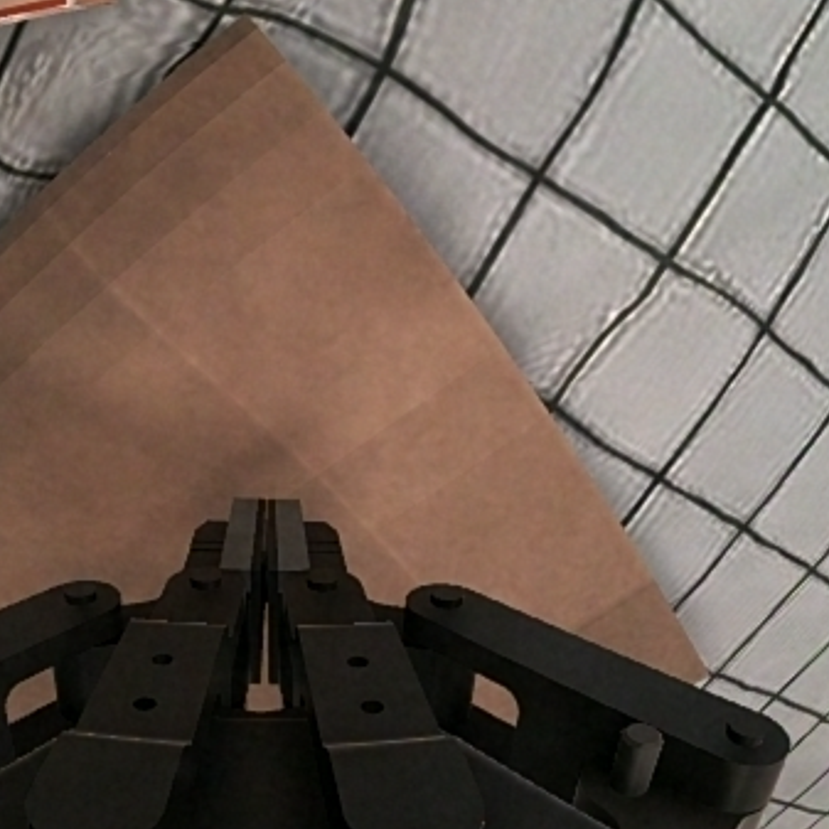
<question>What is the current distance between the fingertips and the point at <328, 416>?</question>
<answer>That's about 34 mm.</answer>
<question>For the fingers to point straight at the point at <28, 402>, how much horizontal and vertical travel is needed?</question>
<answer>49 mm left and 30 mm up, then it's aligned.</answer>
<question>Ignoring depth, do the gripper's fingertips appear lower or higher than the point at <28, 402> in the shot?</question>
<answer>In the shot, the gripper's fingertips appear lower than the point at <28, 402>.</answer>
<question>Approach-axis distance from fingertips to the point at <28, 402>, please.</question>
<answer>Roughly 8 mm.</answer>
